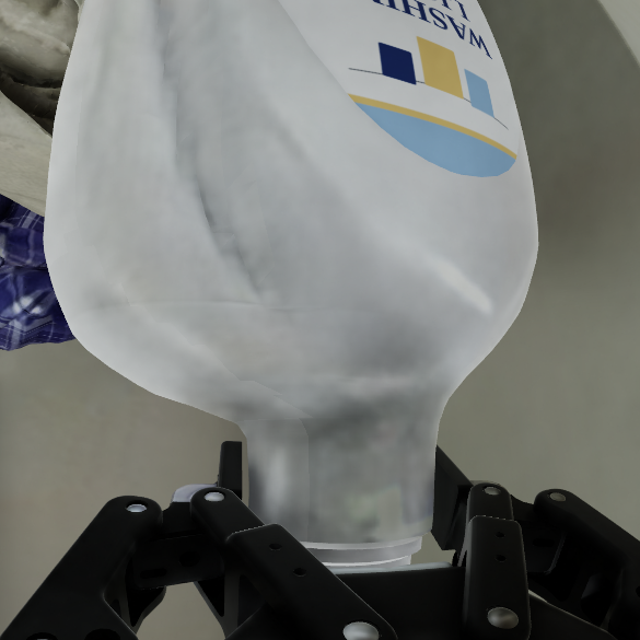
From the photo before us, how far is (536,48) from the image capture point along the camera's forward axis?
30.3cm

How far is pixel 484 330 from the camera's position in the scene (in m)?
0.134

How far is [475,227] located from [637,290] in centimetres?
16.5

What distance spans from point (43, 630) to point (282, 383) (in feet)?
0.226

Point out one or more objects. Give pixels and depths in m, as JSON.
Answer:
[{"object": "white laundry detergent jug", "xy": [310, 290], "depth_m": 0.106}]

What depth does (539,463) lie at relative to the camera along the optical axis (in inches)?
11.10

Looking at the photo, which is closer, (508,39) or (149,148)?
(149,148)

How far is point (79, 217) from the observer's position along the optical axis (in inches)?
3.98

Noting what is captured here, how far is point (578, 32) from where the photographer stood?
0.263 metres

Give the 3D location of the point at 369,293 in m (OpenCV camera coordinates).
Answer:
(0.011, -0.006, 0.111)

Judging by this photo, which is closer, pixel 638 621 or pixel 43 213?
pixel 638 621

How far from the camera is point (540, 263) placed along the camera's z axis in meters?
0.305

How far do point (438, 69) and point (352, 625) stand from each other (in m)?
0.147

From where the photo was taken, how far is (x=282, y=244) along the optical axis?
10.7cm

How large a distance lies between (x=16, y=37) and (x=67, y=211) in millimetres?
199

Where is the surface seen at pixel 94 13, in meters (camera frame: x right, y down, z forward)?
(-0.062, -0.095, 0.116)

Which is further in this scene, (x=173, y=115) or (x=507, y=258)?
(x=507, y=258)

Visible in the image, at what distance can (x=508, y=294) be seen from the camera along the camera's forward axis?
0.461 ft
